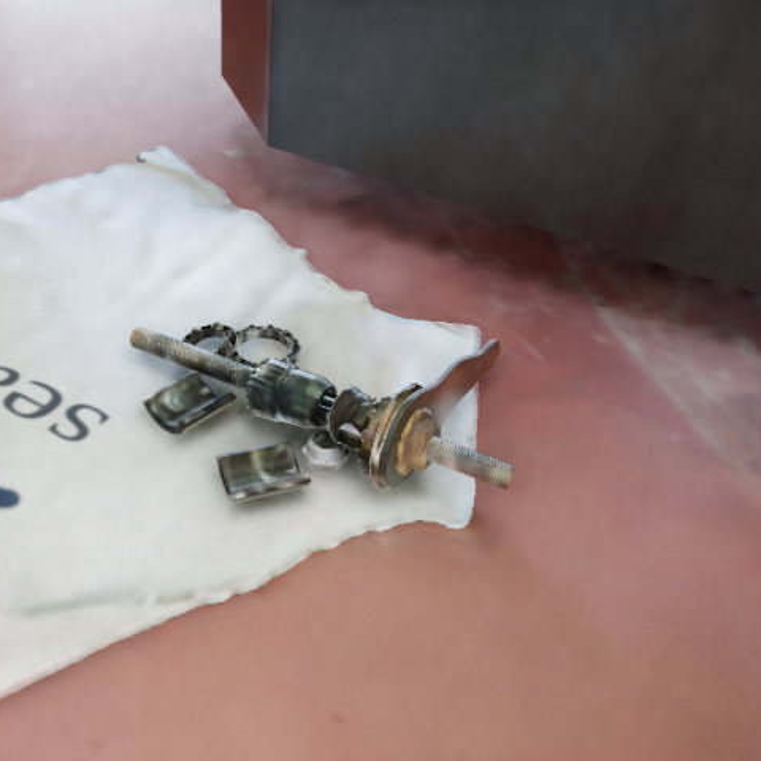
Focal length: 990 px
* **the dark metal cylinder at (297, 390) - width:** 0.9 inches
* **sensor-to-dark metal cylinder at (297, 390) distance:** 14.8 inches
* **range the metal bike component at (405, 439) to the curved metal bracket at (181, 413):** 3.7 inches
